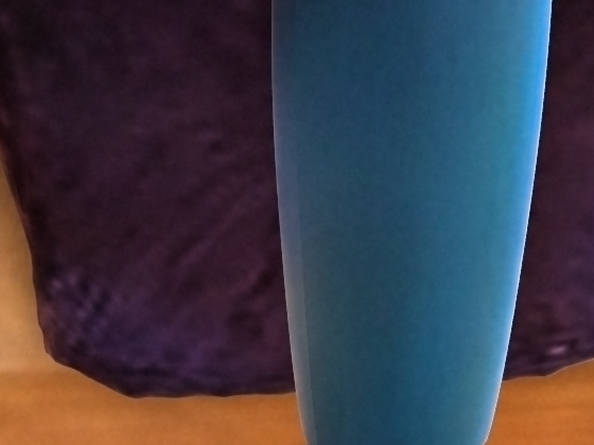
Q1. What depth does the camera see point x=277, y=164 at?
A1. 0.061 m.

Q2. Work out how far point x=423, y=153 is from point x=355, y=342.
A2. ~0.018 m

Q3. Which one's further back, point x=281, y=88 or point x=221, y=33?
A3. It's point x=221, y=33.

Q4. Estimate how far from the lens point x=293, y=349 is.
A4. About 0.068 m.

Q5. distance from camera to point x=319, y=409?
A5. Its depth is about 0.068 m.

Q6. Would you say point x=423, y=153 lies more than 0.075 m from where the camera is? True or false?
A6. false

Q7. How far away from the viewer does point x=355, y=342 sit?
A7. Maybe 0.062 m.

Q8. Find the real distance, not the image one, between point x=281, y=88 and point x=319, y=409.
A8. Roughly 0.030 m in a straight line.

